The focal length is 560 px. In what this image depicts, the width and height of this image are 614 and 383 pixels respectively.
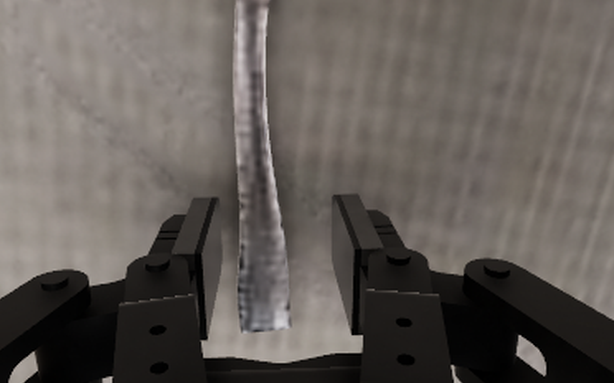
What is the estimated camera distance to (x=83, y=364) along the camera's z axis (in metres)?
0.108

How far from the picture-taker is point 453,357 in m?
0.114

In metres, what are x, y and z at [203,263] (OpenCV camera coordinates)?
(-0.023, 0.016, 0.124)

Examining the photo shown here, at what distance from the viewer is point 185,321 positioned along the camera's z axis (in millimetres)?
87

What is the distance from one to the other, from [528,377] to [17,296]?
0.098 m

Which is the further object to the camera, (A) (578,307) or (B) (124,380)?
(A) (578,307)

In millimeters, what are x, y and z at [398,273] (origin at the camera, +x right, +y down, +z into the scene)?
(18, 16, 111)

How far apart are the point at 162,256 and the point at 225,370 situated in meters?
0.035

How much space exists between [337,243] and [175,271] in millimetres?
52

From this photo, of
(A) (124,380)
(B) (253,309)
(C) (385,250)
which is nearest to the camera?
(A) (124,380)

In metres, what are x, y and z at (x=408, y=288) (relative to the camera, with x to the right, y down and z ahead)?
(0.019, 0.018, 0.106)

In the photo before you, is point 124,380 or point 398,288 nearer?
point 124,380

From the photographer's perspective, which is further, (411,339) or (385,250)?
(385,250)

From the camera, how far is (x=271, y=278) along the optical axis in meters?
0.187

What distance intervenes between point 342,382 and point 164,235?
0.071 m

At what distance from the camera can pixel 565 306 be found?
0.100 metres

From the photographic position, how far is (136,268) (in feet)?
0.369

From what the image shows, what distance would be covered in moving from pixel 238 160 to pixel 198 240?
5.1 cm

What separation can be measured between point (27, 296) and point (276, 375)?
1.99 inches

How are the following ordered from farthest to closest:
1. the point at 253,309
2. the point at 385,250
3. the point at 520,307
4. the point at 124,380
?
1. the point at 253,309
2. the point at 385,250
3. the point at 520,307
4. the point at 124,380

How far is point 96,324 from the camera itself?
10.6cm

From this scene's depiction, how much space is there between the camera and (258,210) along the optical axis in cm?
17.8

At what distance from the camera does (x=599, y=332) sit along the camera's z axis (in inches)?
3.67
